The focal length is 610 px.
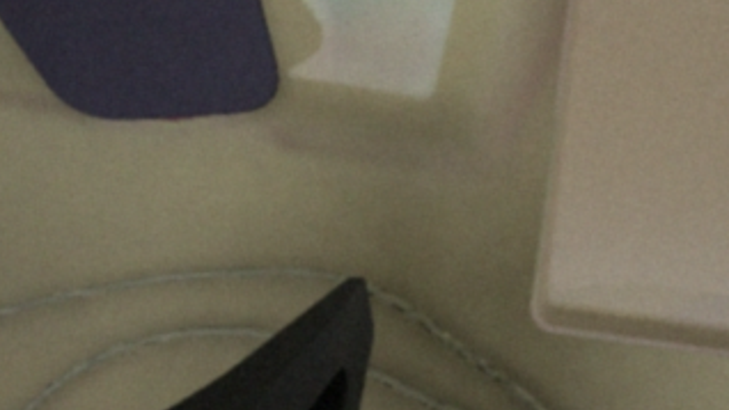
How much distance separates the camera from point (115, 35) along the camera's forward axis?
0.27 metres

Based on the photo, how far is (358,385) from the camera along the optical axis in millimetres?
116

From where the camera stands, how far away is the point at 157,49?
0.26 m

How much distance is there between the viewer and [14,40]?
0.28 meters

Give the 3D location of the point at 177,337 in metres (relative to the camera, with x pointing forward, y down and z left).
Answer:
(0.248, 0.041, 0.056)

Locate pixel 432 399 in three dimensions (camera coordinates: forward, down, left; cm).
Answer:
(21.8, 6.2, -2.7)

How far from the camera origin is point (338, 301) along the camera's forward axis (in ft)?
0.35

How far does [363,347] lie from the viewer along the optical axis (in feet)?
0.39

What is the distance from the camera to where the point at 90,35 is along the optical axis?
0.27 m

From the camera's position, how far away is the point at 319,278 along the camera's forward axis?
234 millimetres

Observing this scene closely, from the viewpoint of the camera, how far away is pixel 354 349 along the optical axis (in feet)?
0.37
